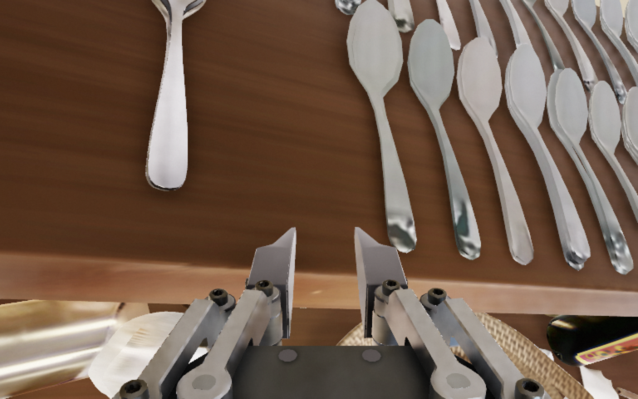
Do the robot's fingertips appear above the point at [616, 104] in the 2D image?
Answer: No.
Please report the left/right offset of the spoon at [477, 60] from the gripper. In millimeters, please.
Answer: Right 129 mm.
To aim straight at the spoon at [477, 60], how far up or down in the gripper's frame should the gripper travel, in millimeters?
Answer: Up 45 mm.
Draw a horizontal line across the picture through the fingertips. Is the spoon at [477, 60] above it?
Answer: Yes.
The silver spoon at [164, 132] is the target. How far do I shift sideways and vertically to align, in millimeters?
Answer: Left 79 mm / up 30 mm.
